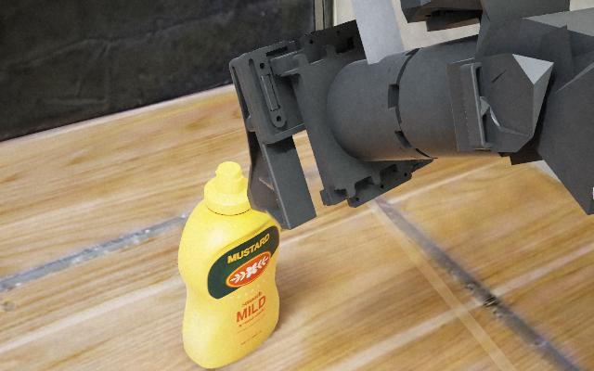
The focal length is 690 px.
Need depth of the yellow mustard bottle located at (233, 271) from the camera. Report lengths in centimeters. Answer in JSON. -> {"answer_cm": 55.7}
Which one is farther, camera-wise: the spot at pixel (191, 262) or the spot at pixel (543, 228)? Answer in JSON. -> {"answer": "spot at pixel (543, 228)"}
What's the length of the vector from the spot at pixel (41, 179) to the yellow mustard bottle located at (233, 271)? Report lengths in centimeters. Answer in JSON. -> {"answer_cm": 38.2}
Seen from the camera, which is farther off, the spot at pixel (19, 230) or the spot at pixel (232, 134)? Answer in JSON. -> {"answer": "spot at pixel (232, 134)"}
